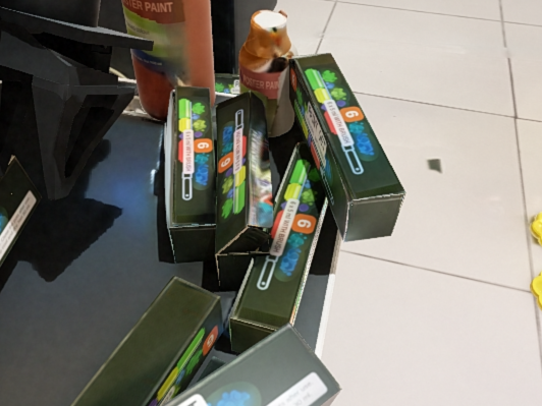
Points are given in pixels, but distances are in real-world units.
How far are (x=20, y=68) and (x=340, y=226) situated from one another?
0.695 feet

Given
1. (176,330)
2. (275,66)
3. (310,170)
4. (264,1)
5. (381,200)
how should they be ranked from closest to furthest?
(176,330) < (381,200) < (310,170) < (275,66) < (264,1)

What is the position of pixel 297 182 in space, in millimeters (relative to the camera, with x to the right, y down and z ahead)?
(20, -15, 372)

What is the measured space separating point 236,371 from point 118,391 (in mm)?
69

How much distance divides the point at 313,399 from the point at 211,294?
0.094 metres

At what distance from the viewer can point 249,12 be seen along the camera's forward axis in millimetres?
890

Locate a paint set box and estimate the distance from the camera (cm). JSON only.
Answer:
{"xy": [327, 127], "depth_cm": 35.7}

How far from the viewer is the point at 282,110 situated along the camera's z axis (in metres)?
0.452

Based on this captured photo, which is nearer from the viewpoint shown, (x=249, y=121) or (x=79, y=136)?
(x=79, y=136)

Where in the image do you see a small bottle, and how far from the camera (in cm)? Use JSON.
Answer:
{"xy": [261, 41], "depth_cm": 41.1}

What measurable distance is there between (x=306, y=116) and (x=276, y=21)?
0.086 meters

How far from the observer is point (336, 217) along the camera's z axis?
1.115ft

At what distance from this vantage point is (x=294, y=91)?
420mm

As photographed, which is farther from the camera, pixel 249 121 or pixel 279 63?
pixel 279 63

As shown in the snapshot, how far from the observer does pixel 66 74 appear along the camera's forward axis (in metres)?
0.234

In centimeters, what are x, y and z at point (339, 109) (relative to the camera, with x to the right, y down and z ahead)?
(5.2, -7.1, 37.0)

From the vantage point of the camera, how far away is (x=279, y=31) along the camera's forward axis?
1.334 ft

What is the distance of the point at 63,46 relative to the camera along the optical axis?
11.01 inches

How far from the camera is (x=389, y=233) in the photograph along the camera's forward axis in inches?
13.17
